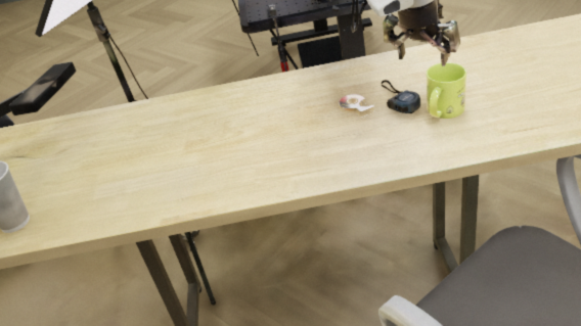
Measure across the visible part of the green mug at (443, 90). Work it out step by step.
True span ≈ 8.1 cm
Edges: (426, 90), (465, 90)
Span in pixels = 465 − 426 = 39 px
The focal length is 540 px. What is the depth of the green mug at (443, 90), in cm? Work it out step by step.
Depth = focal length × true span / span in pixels = 540 × 8.1 / 39 = 112.2 cm
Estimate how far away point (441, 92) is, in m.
1.162
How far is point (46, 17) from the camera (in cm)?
120.9
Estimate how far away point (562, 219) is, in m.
1.774
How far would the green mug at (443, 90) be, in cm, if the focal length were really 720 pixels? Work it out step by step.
Depth = focal length × true span / span in pixels = 720 × 8.1 / 39 = 149.5 cm
